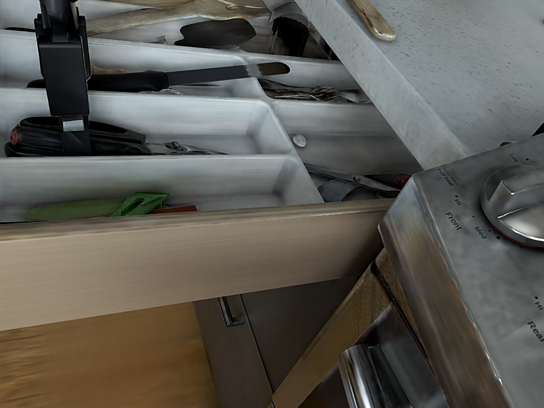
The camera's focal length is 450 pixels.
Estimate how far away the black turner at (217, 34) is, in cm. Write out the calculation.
Actual size ≈ 9.4 cm
Edges: (183, 37), (255, 31)
Size in pixels = √((255 − 183)² + (37 − 31)²) = 72 px
Distance = focal length × actual size / size in pixels = 450 × 9.4 / 72 = 58.8 cm
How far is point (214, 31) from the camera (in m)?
0.576
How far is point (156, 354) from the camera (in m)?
1.082
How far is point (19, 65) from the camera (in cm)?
46.7
